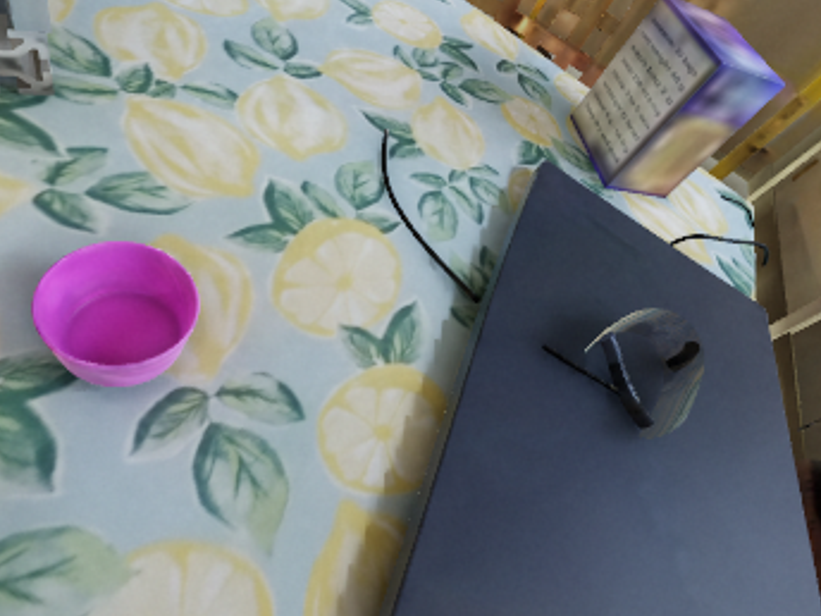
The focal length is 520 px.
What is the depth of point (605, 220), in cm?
40.7
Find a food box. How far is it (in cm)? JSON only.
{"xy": [710, 75], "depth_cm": 38.5}
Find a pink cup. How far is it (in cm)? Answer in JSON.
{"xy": [113, 290], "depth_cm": 23.8}
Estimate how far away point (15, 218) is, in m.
0.243
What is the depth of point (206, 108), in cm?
33.2
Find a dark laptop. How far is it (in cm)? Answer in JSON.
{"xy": [688, 583], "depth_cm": 25.2}
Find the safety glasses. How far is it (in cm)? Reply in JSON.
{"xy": [669, 407], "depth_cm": 30.2}
